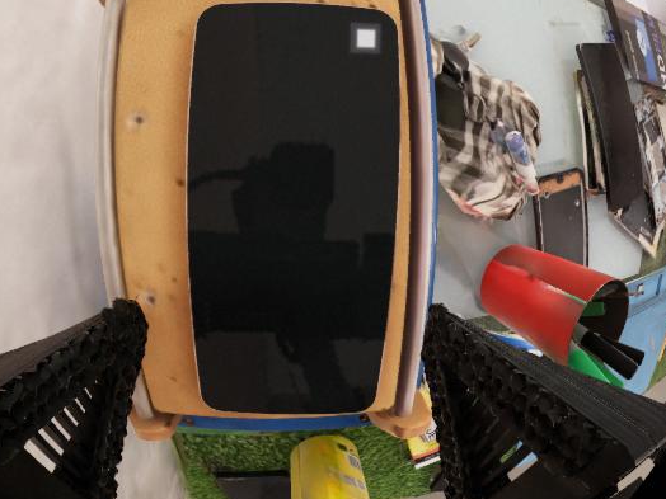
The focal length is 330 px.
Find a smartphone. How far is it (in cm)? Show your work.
Position in the image: (277, 282)
Edges: (185, 208), (399, 208)
Size in pixels = 399 - 185 = 214 px
Physical size ≈ 7.3 cm
Depth = focal length · physical size / size in pixels = 330 · 7.3 / 214 = 11.3 cm
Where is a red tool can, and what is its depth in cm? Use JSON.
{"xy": [548, 281], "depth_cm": 16.9}
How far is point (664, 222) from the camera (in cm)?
24.3
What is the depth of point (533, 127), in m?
0.196
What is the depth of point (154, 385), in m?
0.126
